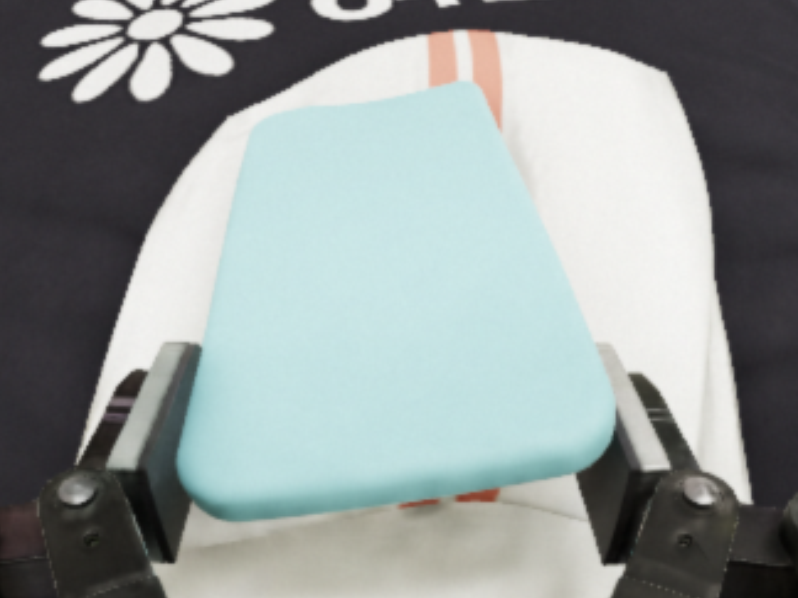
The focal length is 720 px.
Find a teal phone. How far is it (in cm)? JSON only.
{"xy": [328, 355], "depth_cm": 12.1}
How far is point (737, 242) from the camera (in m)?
0.207
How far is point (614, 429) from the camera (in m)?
0.102
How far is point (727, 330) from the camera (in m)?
0.187
